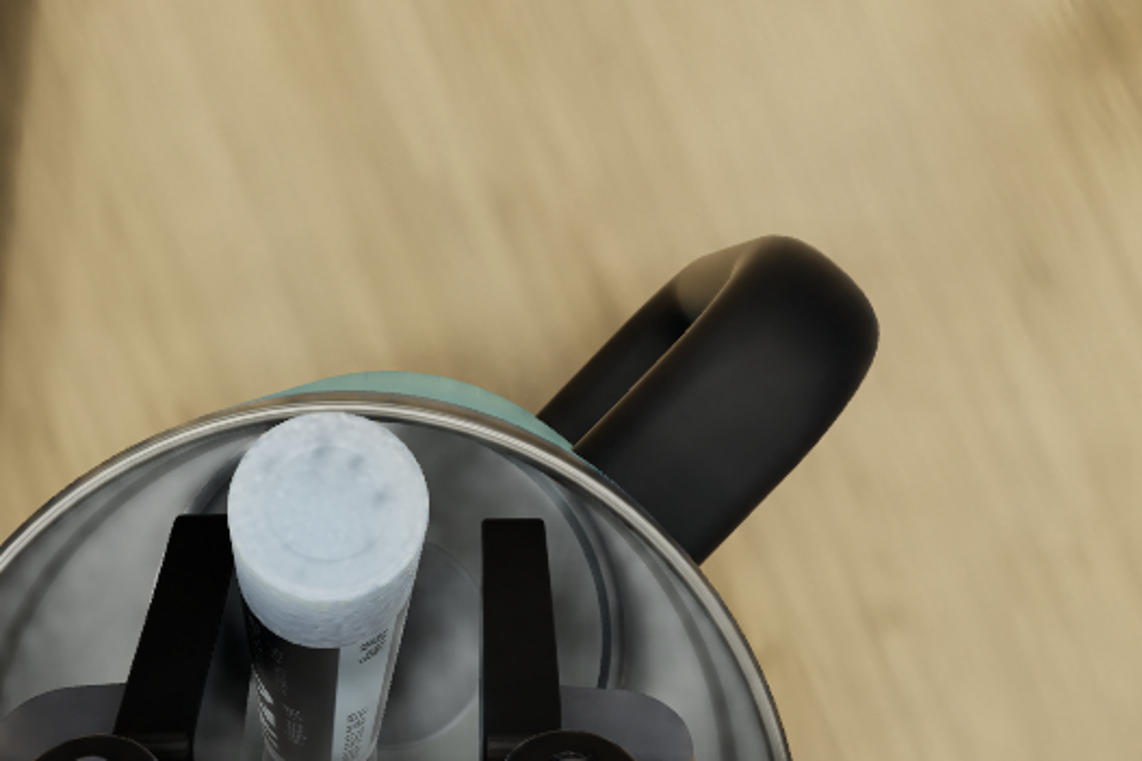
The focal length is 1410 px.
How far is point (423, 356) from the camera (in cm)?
24.9
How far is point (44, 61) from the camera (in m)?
0.25
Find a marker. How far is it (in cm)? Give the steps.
Position in the image: (332, 538)
Opposite edges: (240, 597), (409, 597)
Size in the image = 409 - 240 = 169 px
Actual size: about 1.6 cm
Distance = focal length * actual size / size in the image = 1410 * 1.6 / 169 = 13.3 cm
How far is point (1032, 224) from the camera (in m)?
0.25
